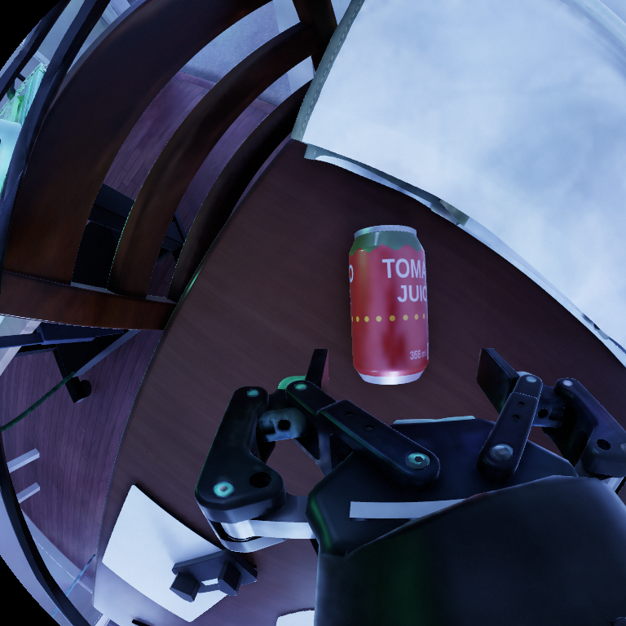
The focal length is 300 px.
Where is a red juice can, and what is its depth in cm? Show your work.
Position in the image: (375, 350)
Edge pixels: (385, 225), (392, 384)
Apparent size = sqrt((392 - 385)**2 + (384 - 225)**2) = 159 px
True size ~ 12.5 cm
Distance from the camera = focal length * true size / apparent size = 300 * 12.5 / 159 = 23.6 cm
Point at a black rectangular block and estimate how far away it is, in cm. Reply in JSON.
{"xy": [224, 565], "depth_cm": 25.0}
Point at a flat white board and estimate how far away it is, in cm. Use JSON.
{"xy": [133, 550], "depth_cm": 26.2}
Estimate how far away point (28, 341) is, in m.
0.239
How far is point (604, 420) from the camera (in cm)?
7.8
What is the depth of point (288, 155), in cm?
27.5
